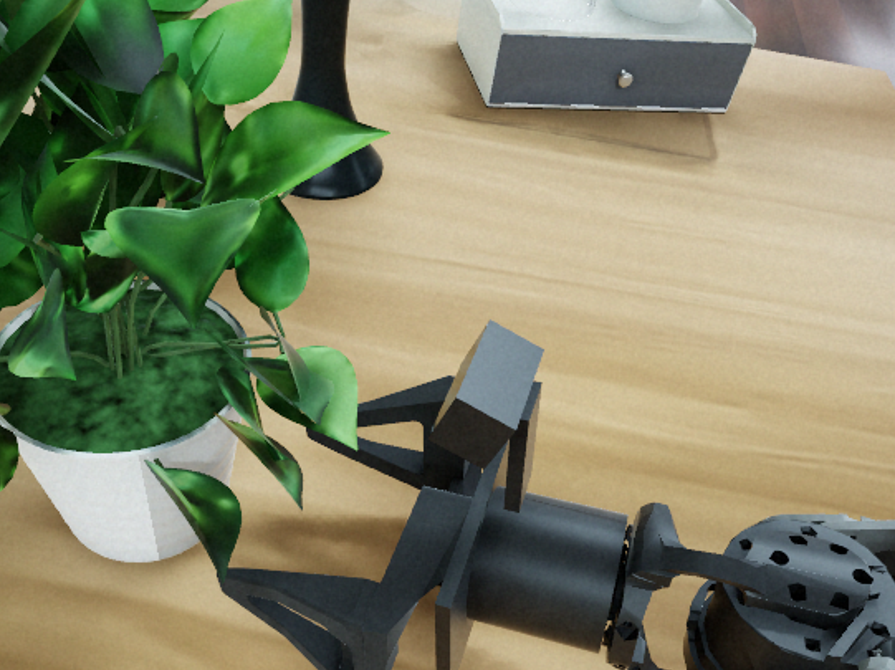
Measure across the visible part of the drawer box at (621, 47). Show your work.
Real size ≈ 26.3 cm
Opposite edges: (458, 29), (747, 61)
Size in the image = sqrt((747 - 458)^2 + (61 - 29)^2) = 291 px
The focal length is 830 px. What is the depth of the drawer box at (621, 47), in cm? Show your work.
Distance from the camera = focal length * real size / size in the image = 830 * 26.3 / 291 = 75.0 cm
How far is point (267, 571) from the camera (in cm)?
32.7
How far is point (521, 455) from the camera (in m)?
0.29
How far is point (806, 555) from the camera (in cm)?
29.3
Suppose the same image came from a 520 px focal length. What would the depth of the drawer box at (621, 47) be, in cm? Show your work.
Distance from the camera = focal length * real size / size in the image = 520 * 26.3 / 291 = 47.0 cm
